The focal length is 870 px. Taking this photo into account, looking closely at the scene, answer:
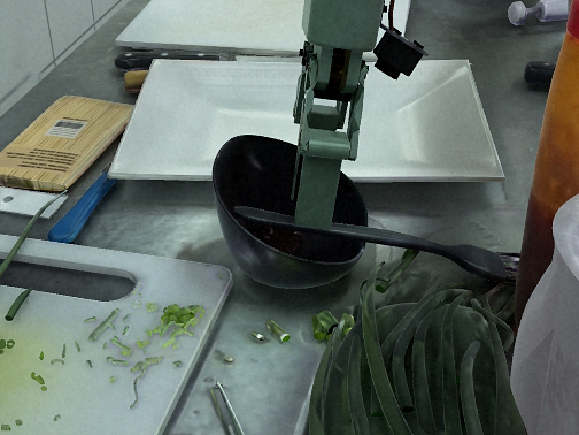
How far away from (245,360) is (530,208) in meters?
0.190

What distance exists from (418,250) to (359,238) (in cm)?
4.1

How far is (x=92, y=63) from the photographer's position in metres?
0.904

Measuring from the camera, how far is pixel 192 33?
3.043 ft

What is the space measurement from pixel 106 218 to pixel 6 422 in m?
0.215

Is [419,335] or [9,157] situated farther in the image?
[9,157]

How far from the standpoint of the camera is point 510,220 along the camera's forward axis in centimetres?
65.5

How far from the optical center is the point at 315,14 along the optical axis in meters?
0.491

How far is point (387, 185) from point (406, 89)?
0.144 m

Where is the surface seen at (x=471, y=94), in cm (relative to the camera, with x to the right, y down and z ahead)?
(15.8, -10.6, 76.3)

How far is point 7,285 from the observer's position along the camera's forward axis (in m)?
0.594

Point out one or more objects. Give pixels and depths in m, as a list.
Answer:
- black basting brush (476,265): 0.579 m
- small knife (68,227): 0.634 m

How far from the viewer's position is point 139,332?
0.542 meters

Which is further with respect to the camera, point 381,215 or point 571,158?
point 381,215

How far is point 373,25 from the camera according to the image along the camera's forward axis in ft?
1.613

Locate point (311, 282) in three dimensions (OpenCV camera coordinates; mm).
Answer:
(14, 41, 557)

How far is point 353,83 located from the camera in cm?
50.1

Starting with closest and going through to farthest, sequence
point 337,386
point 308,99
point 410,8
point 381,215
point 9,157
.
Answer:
1. point 337,386
2. point 308,99
3. point 381,215
4. point 9,157
5. point 410,8
